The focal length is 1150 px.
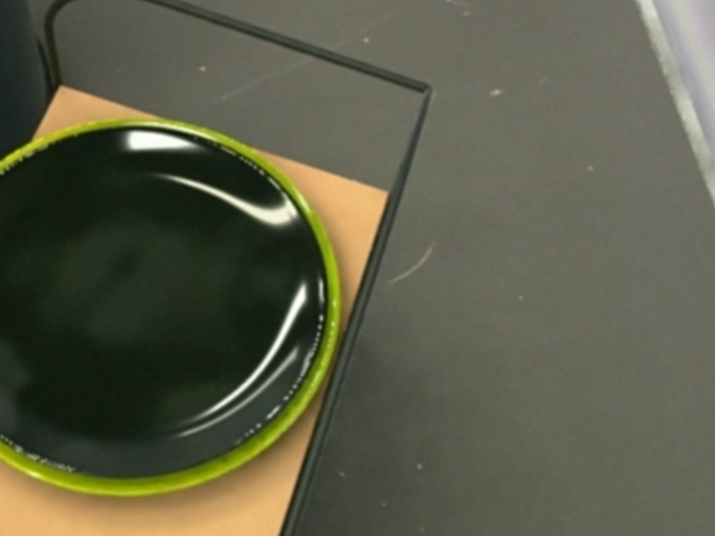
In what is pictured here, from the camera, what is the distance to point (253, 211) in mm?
475

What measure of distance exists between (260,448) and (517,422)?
0.254 m

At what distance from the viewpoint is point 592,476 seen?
0.645 meters

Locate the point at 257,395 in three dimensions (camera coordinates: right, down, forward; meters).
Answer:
(-0.038, 0.048, 0.442)

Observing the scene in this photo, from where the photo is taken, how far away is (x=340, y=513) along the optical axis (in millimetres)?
618

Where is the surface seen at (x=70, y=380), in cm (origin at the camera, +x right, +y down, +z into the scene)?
(-10.8, 4.2, 43.8)

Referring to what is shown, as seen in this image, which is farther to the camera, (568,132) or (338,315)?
(568,132)

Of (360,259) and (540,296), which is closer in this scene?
(360,259)

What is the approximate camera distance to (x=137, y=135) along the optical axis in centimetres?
47.7

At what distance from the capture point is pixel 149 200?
0.473 meters

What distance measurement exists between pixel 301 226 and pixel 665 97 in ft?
1.244

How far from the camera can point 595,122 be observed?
743mm

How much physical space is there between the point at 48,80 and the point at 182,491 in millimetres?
342

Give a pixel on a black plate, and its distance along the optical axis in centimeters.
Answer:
(38, 285), 45.1 centimeters

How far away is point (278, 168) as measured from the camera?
0.500m

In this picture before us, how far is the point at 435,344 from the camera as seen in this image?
0.665 m

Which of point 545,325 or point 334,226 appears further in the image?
point 545,325

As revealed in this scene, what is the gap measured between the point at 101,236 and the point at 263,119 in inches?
10.33
